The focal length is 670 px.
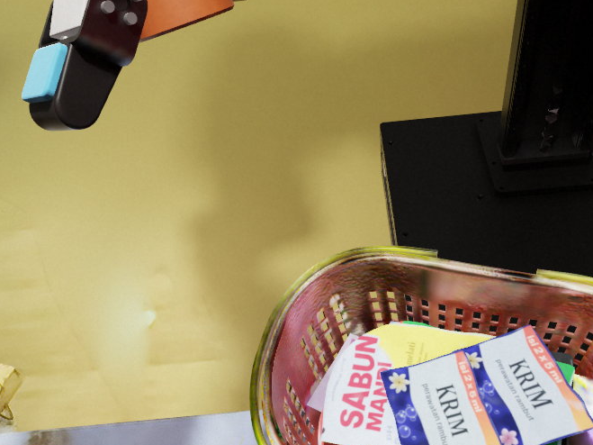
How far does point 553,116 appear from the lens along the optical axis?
3.427 ft

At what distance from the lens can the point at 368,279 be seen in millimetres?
516

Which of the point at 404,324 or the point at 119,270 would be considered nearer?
the point at 404,324

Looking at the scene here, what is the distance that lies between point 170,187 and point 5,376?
616 millimetres

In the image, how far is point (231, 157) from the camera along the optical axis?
182.4cm

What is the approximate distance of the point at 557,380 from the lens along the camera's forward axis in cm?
45.9

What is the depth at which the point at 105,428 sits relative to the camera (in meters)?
0.584

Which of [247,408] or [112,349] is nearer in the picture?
[247,408]

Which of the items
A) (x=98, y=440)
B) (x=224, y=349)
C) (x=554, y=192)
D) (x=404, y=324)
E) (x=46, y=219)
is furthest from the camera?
(x=46, y=219)

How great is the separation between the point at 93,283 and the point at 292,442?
1.220m

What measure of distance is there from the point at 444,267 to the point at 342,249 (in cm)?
107.8

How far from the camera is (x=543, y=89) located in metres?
1.042

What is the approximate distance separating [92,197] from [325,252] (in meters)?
0.664

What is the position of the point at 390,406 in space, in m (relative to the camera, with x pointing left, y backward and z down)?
(-0.065, -0.464, 0.127)

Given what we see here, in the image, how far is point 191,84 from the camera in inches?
81.17

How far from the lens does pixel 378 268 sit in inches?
20.02

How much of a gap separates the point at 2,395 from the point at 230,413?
1009mm

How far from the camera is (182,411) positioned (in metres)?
1.352

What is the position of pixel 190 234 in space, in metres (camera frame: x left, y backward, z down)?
(0.263, -1.658, 0.030)

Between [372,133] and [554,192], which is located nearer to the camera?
[554,192]

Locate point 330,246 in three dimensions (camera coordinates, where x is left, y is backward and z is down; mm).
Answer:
(-81, -1580, 56)

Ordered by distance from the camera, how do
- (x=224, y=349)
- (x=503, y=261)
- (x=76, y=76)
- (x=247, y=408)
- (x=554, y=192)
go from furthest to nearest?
1. (x=224, y=349)
2. (x=247, y=408)
3. (x=554, y=192)
4. (x=503, y=261)
5. (x=76, y=76)

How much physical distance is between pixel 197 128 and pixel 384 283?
1.480m
